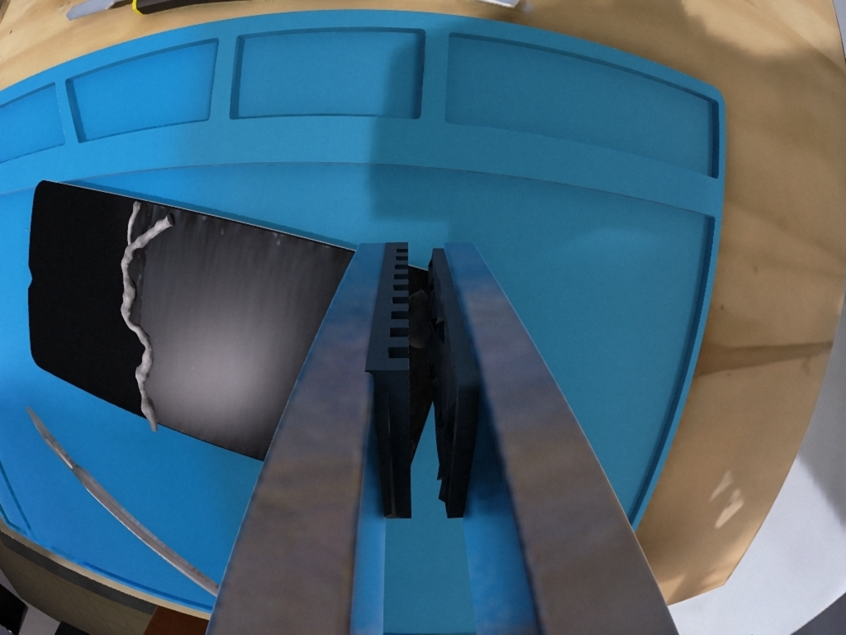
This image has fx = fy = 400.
The three-part move needed to put the fingertips on the silver scalpel is 0.170 meters left, 0.073 meters down and 0.017 meters forward.
